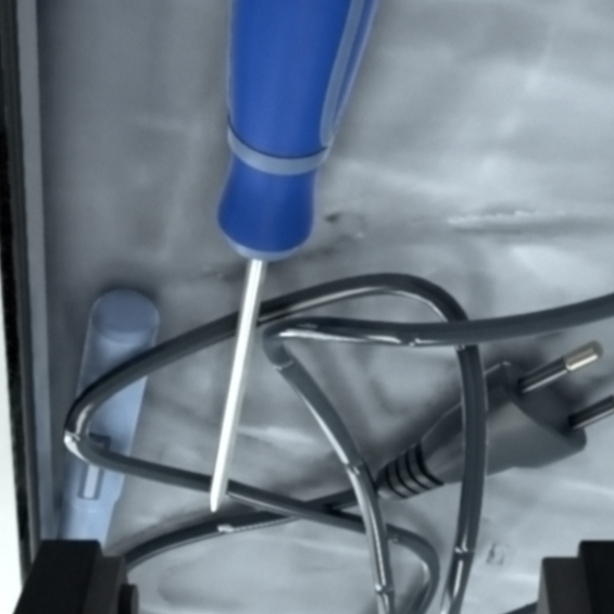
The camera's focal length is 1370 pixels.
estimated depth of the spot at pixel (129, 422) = 28 cm
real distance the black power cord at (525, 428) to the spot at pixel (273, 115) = 10 cm
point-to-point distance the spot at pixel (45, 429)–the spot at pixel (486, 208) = 10 cm
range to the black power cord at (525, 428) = 28 cm
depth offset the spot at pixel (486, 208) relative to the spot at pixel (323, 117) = 4 cm
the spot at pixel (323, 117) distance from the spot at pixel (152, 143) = 4 cm
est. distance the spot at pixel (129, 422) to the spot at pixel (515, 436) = 8 cm
